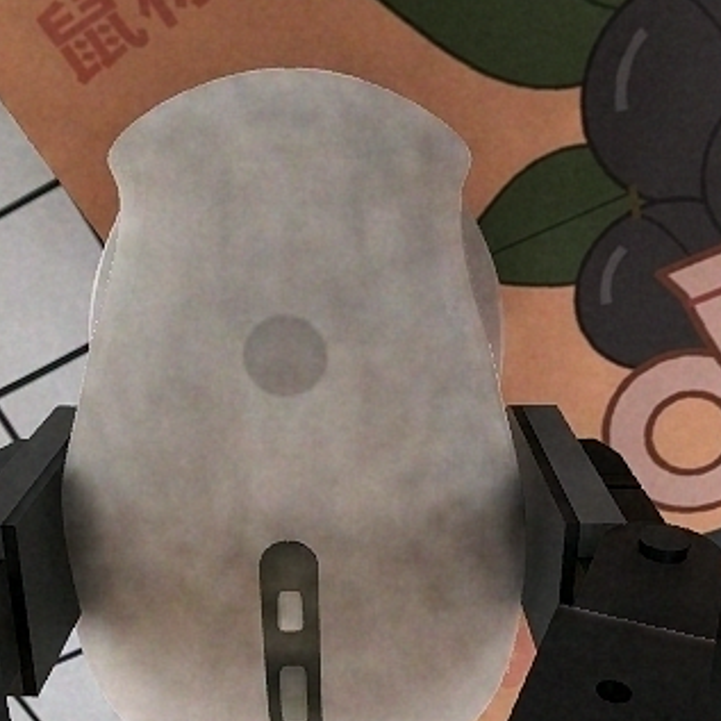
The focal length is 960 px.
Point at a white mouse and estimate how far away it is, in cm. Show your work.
Position in the image: (269, 471)
Edge pixels: (73, 428), (500, 385)
Size in the image = √((500 − 73)² + (428 − 385)²) = 429 px
Real size ≈ 5.0 cm
Distance = focal length × real size / size in the image = 960 × 5.0 / 429 = 11.2 cm
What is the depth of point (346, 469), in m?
0.107
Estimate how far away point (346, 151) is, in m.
0.102
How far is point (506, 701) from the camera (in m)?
0.203
